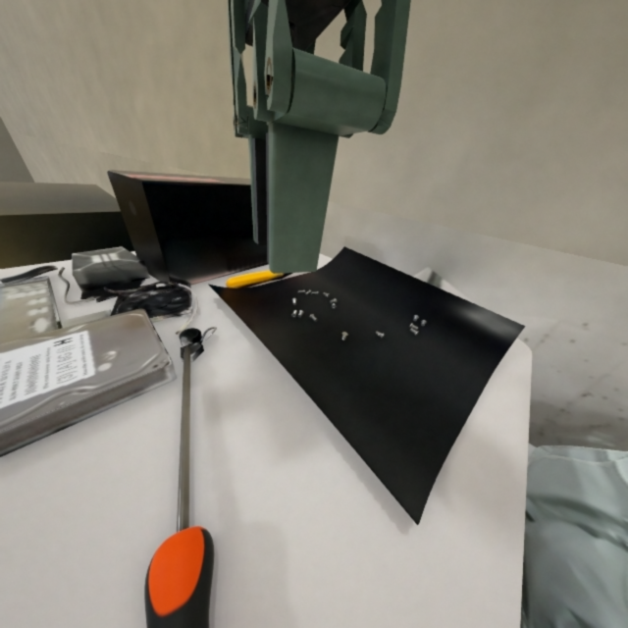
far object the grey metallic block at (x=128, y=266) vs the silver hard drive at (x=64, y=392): the grey metallic block
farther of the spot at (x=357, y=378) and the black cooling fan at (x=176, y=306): the black cooling fan at (x=176, y=306)
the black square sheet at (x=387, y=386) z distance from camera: 8.4 inches
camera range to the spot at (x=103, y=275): 11.4 inches
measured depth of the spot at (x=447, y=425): 7.4 inches
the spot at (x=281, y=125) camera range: 2.6 inches
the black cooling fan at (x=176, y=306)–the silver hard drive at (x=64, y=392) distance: 5.5 inches
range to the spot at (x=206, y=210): 11.6 inches
